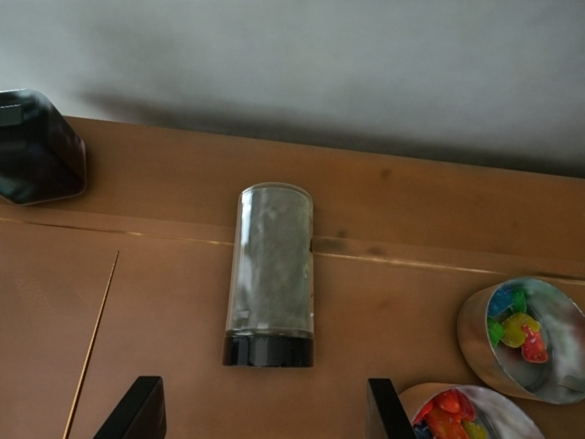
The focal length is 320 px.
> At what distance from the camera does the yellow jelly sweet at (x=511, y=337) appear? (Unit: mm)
About 182mm
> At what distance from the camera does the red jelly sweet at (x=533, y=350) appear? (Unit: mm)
About 179mm
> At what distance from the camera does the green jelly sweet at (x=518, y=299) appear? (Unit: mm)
About 187mm
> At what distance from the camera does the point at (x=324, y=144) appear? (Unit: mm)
About 290mm
